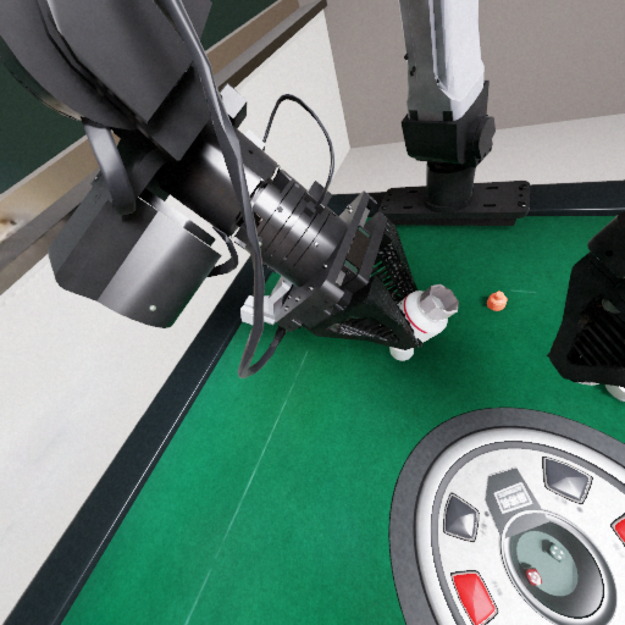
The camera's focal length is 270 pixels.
Distance, the spot at pixel (x=133, y=73) to the small white medicine bottle at (x=416, y=309) (mm)? Return JSON.
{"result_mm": 189}
Distance, the spot at pixel (x=252, y=346) to the spot at pixel (x=75, y=253) (mm)? Return JSON.
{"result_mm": 94}
Distance, the spot at pixel (x=568, y=153) to the spot at pixel (x=361, y=328) (mm)? Return JSON.
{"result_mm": 2015}
Distance, the spot at pixel (x=470, y=433) to the spot at pixel (x=20, y=61) (mm)? Return JSON.
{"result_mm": 361}
Please report the distance between the lens and the small white medicine bottle at (x=416, y=309). I need it in mm. Return JSON.
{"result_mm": 197}
What's the z-distance of the spot at pixel (x=568, y=153) from the camera (mm)? Return JSON.
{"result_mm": 1459}
